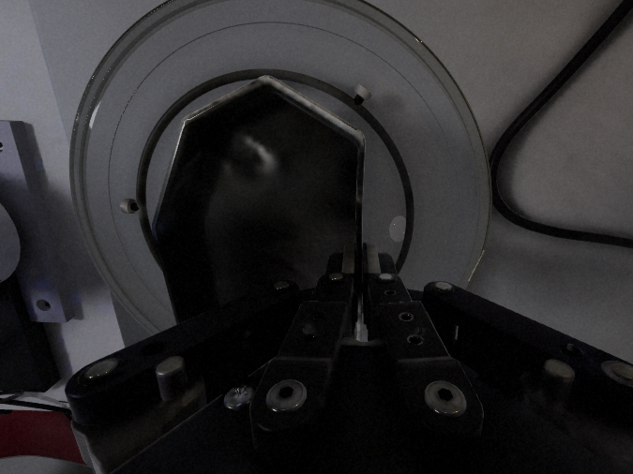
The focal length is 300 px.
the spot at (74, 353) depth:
49 centimetres
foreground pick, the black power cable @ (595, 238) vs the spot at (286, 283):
the spot at (286, 283)
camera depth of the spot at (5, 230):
39 centimetres
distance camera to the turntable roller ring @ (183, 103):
18 centimetres
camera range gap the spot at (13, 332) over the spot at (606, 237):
27 centimetres
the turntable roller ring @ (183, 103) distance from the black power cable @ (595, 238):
28 centimetres
